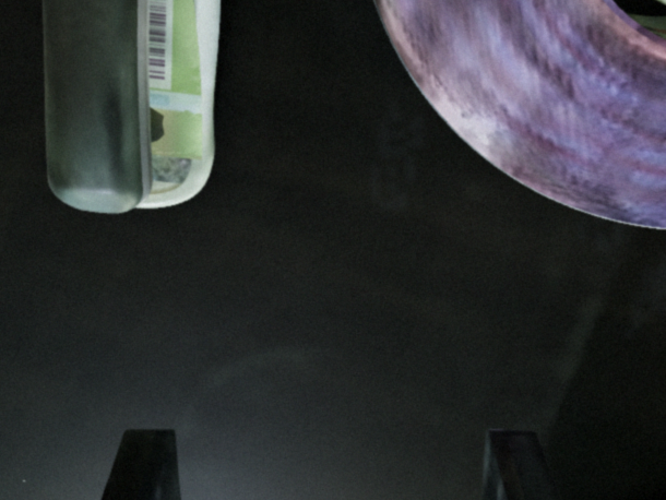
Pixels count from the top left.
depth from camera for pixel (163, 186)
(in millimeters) about 201 millimeters
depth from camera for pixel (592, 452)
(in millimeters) about 273 millimeters
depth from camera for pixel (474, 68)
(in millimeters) about 170 millimeters
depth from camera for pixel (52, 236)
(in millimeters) about 237 millimeters
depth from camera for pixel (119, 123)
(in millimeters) about 155 millimeters
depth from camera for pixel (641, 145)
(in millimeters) about 177 millimeters
